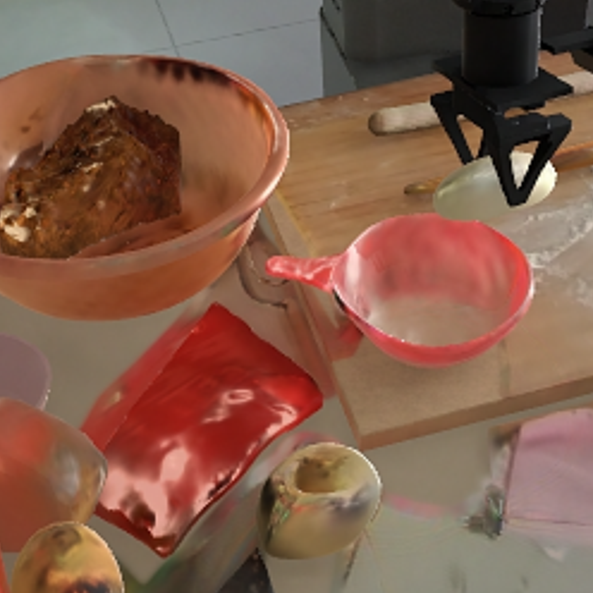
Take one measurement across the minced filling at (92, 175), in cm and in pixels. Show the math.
Real size ≈ 19.9 cm
Opposite edges: (0, 213), (179, 140)
Apparent size = √((179 − 0)² + (213 − 140)²) = 193 px
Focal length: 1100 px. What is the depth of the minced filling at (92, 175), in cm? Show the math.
Depth = focal length × real size / apparent size = 1100 × 19.9 / 193 = 113.4 cm
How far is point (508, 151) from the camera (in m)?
0.831
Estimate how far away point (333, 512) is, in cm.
78.0
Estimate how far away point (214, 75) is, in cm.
111.2
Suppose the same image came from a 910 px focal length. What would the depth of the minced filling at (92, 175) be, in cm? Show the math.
Depth = focal length × real size / apparent size = 910 × 19.9 / 193 = 93.8 cm
